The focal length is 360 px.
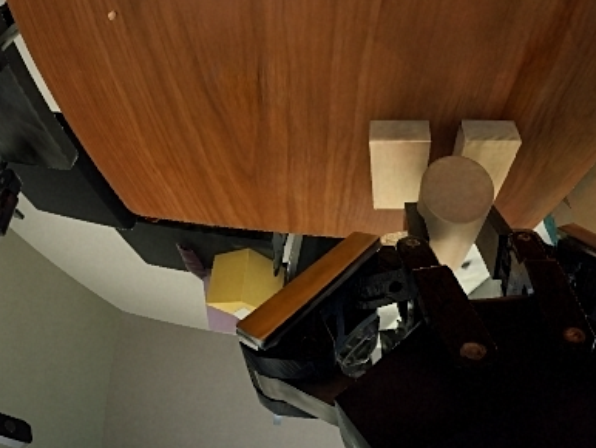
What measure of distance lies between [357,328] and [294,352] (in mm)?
44

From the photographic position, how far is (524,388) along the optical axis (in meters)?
0.060

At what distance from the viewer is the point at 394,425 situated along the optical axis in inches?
2.38

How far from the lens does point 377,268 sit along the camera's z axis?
0.118 metres

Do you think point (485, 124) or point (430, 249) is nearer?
point (430, 249)

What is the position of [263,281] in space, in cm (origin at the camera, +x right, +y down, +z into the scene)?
(-12.1, 19.7, 120.8)

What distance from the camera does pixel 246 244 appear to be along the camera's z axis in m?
1.176

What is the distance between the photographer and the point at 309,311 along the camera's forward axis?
0.092 metres

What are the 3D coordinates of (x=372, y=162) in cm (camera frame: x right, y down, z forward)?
(3.6, -2.9, 16.7)

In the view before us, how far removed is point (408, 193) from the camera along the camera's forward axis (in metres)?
0.187

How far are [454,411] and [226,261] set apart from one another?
1.219 m

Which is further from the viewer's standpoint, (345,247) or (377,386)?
(345,247)

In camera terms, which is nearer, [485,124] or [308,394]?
[308,394]

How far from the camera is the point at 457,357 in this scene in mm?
66

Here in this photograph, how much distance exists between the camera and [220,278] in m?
1.223

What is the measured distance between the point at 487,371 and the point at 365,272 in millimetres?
55

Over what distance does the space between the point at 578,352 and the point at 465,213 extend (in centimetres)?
7.9
